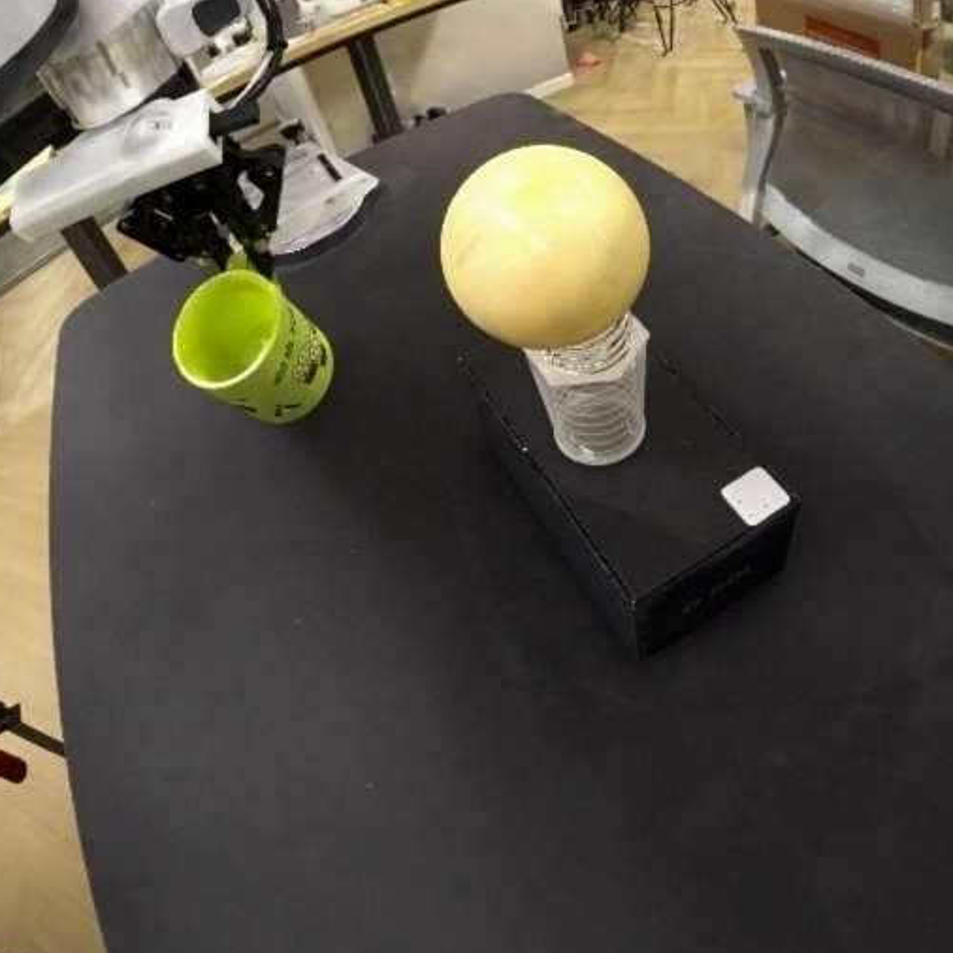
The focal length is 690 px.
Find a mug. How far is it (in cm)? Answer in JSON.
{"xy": [238, 307], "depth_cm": 48.0}
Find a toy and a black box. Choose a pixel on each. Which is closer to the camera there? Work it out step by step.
Toy: at (535, 228), depth ≈ 20.0 cm
Black box: at (652, 532), depth ≈ 32.1 cm
Comparison: 20.0 < 32.1
Answer: toy
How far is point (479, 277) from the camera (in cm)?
21.2
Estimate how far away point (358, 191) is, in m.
0.728
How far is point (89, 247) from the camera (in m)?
1.582
